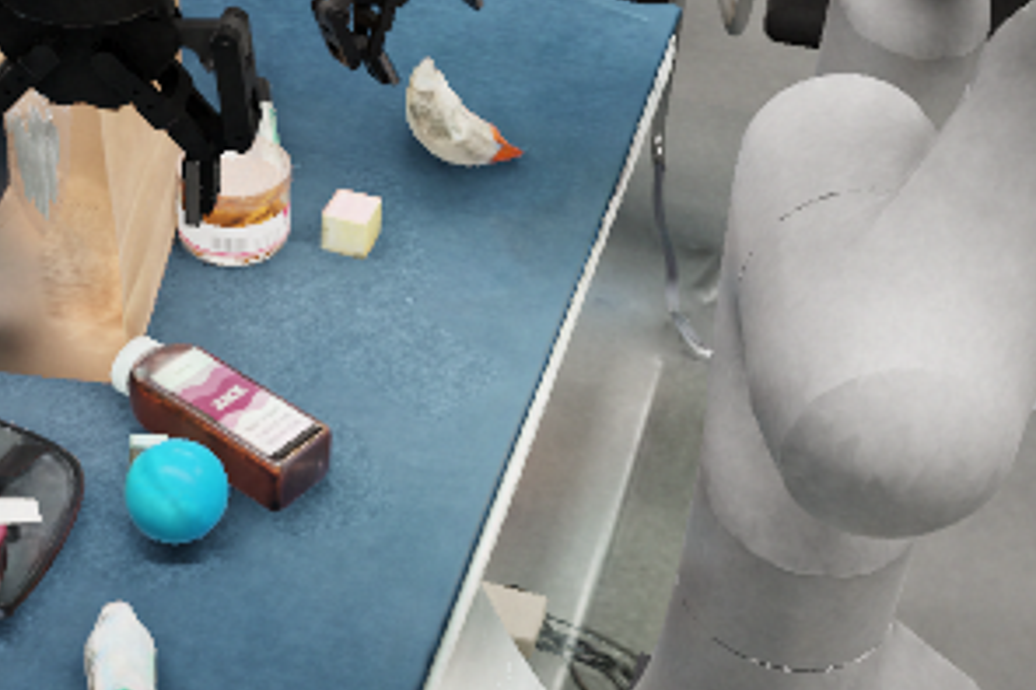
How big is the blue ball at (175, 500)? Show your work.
Actual span ≈ 6.2 cm
Endpoints: (175, 437), (175, 542)
Span in pixels = 542 - 437 = 105 px
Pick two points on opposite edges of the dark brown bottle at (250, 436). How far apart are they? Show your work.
Actual span ≈ 14.5 cm
Endpoints: (136, 361), (317, 480)
Span in pixels = sqrt((317 - 136)^2 + (480 - 361)^2) = 217 px
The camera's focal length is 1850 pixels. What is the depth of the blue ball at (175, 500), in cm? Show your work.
Depth = focal length * actual span / span in pixels = 1850 * 6.2 / 105 = 109.2 cm
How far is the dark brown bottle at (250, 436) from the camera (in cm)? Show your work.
Depth = focal length * actual span / span in pixels = 1850 * 14.5 / 217 = 123.6 cm
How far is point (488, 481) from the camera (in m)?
1.205
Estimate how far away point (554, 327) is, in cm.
133.7
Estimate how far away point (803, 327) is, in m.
0.744
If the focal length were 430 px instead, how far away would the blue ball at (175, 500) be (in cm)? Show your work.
Depth = focal length * actual span / span in pixels = 430 * 6.2 / 105 = 25.4 cm
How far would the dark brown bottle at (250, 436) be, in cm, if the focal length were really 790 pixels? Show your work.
Depth = focal length * actual span / span in pixels = 790 * 14.5 / 217 = 52.8 cm
